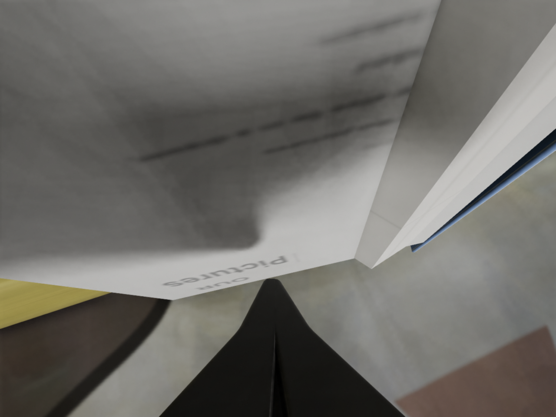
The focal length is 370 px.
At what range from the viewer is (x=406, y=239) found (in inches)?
6.17

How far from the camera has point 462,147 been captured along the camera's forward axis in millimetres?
57

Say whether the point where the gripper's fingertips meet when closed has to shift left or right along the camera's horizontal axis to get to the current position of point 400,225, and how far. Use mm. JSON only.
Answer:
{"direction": "right", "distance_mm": 37}

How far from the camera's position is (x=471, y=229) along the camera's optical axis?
0.279 metres

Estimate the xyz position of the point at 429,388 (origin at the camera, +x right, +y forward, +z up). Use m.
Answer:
(0.090, 0.219, -0.107)

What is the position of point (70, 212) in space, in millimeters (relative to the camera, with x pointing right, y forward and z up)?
(-39, 69, -1)

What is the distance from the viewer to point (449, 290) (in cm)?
25.3

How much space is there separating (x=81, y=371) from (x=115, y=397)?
2.5 centimetres

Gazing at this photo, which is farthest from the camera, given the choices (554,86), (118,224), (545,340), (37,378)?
(545,340)

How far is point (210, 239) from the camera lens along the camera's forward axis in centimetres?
10.5

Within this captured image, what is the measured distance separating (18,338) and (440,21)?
26.1 cm

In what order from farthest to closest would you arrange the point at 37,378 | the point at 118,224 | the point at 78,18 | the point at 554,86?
the point at 37,378, the point at 118,224, the point at 554,86, the point at 78,18

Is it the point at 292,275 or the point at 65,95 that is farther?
the point at 292,275

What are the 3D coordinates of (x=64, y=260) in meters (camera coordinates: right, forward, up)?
(-0.055, 0.096, -0.013)

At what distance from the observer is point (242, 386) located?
0.058 metres

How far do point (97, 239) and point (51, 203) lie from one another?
0.077ft

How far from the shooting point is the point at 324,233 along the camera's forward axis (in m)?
0.128

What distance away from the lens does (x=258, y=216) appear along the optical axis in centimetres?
9.4

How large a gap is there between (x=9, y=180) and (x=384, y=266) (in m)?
0.238

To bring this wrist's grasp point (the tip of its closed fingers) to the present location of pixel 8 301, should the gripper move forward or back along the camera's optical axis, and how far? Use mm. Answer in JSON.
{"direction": "forward", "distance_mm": 63}

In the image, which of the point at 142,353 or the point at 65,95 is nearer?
the point at 65,95

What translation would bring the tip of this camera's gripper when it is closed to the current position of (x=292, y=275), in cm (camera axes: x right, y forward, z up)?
(1.2, 13.4, -1.8)

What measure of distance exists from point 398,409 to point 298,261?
0.381 feet

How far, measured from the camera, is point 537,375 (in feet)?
0.748

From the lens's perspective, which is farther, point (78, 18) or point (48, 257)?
point (48, 257)

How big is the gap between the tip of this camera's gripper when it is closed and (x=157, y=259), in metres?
0.037

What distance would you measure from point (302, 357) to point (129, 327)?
0.188 metres
